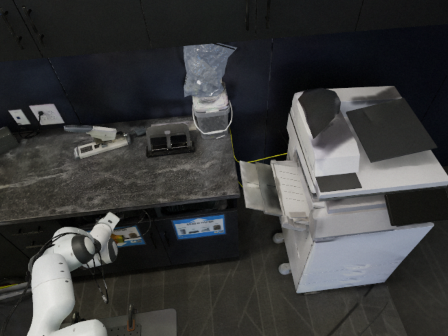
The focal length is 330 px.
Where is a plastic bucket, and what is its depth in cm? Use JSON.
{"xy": [209, 121], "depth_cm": 181.0}
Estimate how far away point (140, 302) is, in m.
2.185
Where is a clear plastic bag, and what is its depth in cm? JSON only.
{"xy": [203, 64], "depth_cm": 166.2}
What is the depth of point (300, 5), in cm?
129.9
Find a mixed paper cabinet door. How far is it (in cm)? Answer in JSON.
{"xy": [211, 227], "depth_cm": 193.3}
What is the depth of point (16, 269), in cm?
201.8
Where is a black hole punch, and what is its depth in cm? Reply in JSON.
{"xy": [165, 132], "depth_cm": 182.5}
